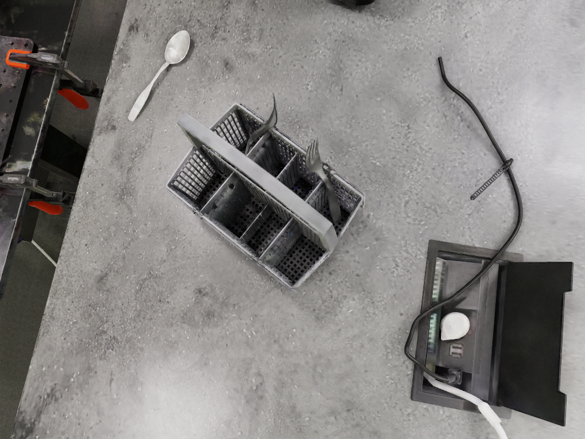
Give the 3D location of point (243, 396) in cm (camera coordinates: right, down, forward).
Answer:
(-7.0, 25.5, 63.5)

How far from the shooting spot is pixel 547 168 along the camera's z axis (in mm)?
666

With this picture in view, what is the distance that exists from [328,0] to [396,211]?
1.236ft

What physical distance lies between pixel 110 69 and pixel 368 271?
54.1 cm

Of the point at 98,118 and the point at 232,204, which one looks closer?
the point at 232,204

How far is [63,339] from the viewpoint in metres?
0.67

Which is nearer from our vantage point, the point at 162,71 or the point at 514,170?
the point at 514,170

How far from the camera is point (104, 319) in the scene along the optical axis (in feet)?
2.19

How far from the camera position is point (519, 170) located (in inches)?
26.32

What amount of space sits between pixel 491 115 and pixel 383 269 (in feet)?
0.97

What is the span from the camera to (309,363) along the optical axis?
0.64 m

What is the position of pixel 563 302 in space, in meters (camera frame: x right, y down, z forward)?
(0.343, 0.105, 0.561)

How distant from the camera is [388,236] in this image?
66.3 centimetres

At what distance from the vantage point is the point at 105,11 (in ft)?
6.16

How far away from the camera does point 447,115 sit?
2.270 ft

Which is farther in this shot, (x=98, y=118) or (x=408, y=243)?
(x=98, y=118)

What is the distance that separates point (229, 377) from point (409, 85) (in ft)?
1.73
